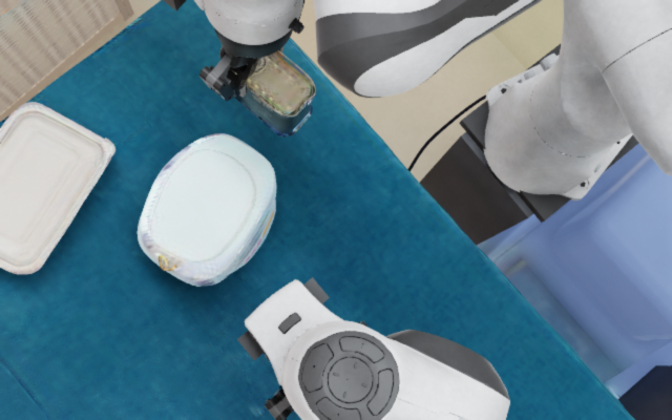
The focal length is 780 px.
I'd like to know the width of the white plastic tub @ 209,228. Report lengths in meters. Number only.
0.145

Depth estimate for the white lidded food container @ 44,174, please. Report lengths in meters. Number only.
0.932

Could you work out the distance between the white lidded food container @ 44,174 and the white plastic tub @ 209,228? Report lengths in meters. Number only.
0.220

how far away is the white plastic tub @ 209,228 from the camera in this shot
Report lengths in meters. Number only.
0.883

